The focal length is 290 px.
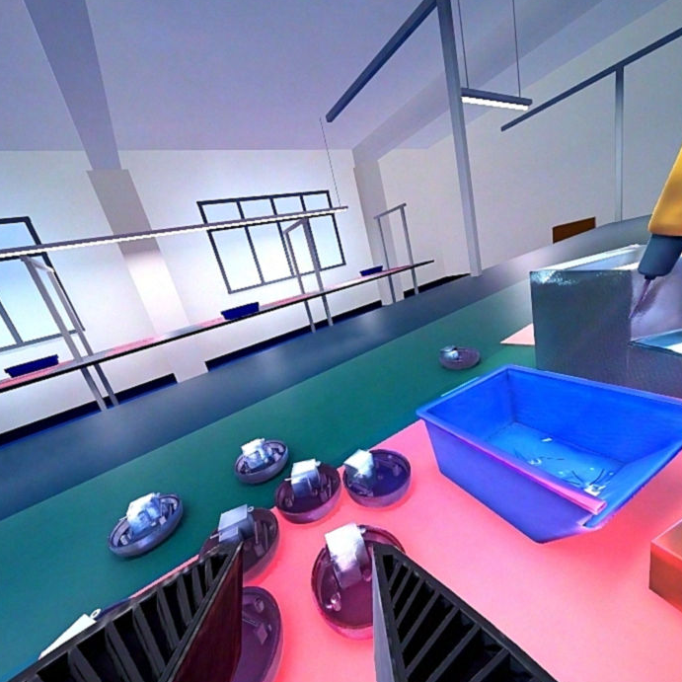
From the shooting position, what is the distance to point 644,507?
0.622 ft

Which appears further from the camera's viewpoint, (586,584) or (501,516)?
(501,516)

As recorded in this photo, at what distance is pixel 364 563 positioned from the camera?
192 millimetres

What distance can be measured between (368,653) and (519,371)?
251 millimetres

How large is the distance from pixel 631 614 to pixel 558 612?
0.108 feet

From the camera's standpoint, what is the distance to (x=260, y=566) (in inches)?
7.98

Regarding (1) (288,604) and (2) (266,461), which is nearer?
(1) (288,604)

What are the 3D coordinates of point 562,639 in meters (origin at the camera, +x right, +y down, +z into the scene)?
(0.111, 0.150, 0.138)

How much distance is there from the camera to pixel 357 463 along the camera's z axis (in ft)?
0.869

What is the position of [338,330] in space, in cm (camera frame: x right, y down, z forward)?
(-1.2, -3.2, 104.8)

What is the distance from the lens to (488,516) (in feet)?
0.691

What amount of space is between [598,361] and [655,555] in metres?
0.211

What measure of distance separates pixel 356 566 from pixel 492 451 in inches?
4.55

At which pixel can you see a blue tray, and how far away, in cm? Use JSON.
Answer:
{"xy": [484, 421], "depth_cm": 28.5}

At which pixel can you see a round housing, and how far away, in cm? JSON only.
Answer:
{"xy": [133, 540], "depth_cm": 27.1}

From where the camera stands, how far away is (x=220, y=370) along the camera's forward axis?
894 millimetres

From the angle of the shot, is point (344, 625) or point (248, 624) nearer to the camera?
point (344, 625)

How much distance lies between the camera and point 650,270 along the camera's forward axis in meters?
0.218

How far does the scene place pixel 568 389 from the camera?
0.812ft

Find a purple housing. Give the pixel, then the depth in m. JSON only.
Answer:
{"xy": [447, 357], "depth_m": 0.499}
